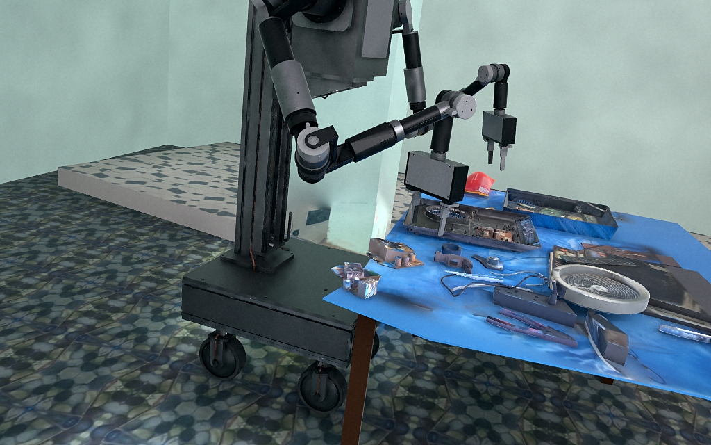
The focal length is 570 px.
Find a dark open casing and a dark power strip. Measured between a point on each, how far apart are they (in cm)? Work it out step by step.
Dark open casing: at (606, 215), depth ≈ 191.4 cm
Dark power strip: at (514, 297), depth ≈ 116.3 cm
Difference in the image plane ≈ 54.6 cm
Depth difference = 191.4 - 116.3 = 75.1 cm
Distance = sqrt(difference in the image plane^2 + depth difference^2) = sqrt(54.6^2 + 75.1^2) = 92.9 cm
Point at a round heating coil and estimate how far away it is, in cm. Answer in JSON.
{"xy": [569, 279], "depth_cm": 124.3}
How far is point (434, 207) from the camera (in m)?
1.754
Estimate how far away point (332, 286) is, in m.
1.737
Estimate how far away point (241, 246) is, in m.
1.839
